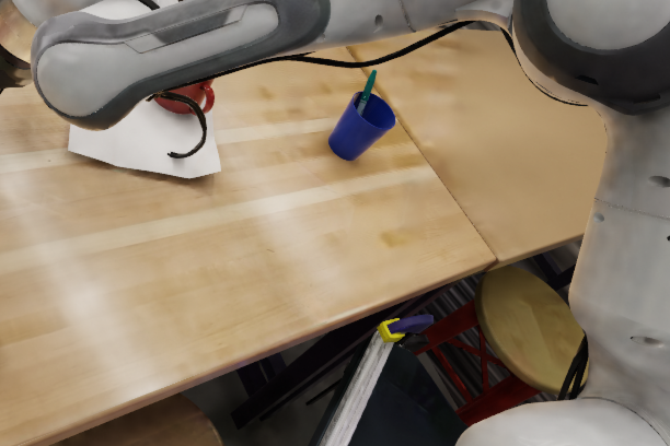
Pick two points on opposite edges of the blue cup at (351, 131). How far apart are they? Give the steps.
Physical span ≈ 11.8 cm
Edge pixels: (332, 151), (383, 100)
Span in pixels = sqrt((383 - 332)^2 + (151 - 100)^2) = 72 px
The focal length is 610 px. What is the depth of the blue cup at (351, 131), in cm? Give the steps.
Depth = focal length * physical span / span in pixels = 610 * 11.8 / 72 = 100.0 cm
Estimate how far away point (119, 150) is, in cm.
81.6
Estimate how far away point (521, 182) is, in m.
1.228
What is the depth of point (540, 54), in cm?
36.8
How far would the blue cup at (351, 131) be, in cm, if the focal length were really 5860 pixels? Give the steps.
Depth = focal length * physical span / span in pixels = 5860 * 11.8 / 72 = 960.4 cm
